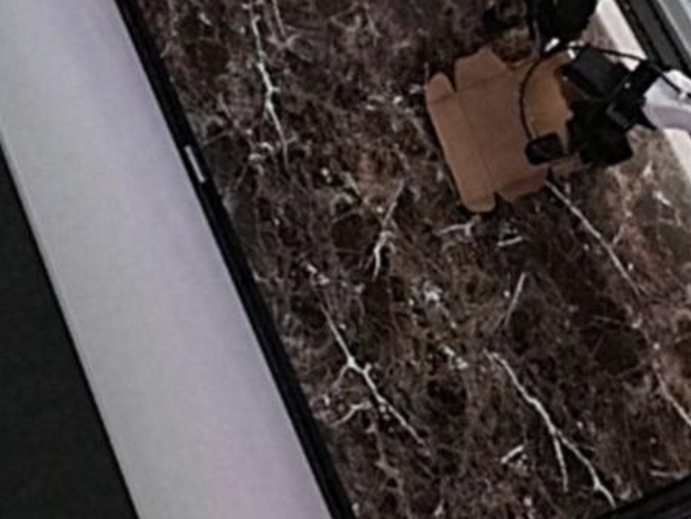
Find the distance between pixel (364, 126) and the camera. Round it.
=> 1.9 meters
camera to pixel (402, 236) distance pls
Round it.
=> 1.8 meters
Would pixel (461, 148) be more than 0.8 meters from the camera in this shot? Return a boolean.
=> true
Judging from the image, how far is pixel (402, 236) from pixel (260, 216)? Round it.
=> 0.2 meters
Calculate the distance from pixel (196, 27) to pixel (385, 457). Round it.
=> 0.8 meters
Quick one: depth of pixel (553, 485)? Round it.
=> 1.7 meters
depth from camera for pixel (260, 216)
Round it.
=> 1.9 meters
